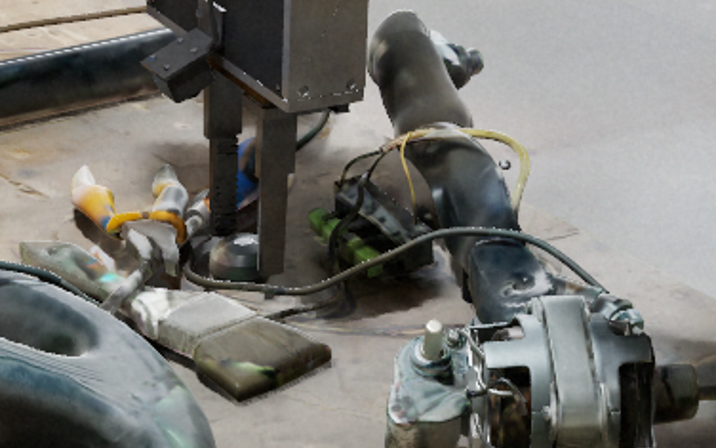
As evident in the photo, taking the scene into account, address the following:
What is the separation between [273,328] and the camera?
142.8 cm

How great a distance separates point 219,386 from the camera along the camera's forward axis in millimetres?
1389

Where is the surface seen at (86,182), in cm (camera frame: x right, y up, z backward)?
(-14.6, 2.3, -156.9)

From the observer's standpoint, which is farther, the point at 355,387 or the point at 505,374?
the point at 355,387

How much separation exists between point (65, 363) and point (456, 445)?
0.609 feet

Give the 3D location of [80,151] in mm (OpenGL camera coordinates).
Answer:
(-158, 41, -1666)

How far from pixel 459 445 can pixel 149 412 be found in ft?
0.492

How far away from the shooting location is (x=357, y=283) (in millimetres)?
1517

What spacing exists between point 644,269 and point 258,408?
267 millimetres

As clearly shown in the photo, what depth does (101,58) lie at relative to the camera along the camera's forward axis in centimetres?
171.8

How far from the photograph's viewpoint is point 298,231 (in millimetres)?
1575

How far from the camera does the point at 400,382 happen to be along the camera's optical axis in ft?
4.244

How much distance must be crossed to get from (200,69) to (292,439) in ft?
0.663

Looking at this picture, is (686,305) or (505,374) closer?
(505,374)

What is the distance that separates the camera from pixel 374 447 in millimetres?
1351

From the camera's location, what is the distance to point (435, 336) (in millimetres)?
1283

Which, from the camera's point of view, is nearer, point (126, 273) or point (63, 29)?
point (126, 273)
